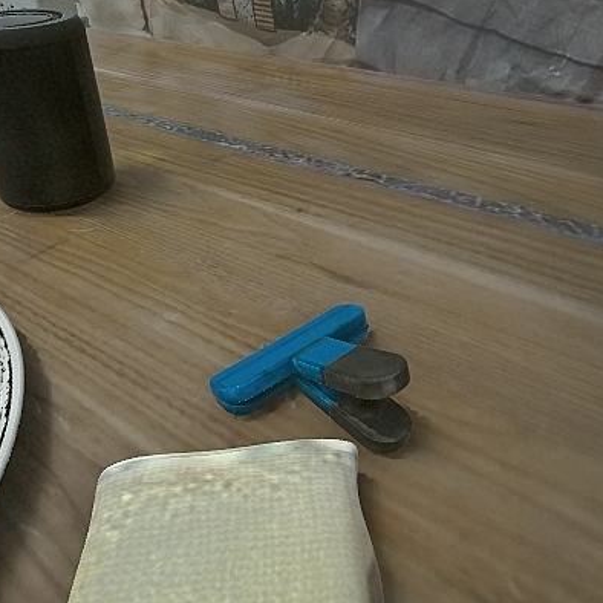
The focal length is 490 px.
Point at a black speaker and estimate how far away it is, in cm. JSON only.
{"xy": [31, 65], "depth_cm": 26.9}
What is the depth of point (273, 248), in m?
0.286
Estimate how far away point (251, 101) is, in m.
0.499
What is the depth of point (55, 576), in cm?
14.8
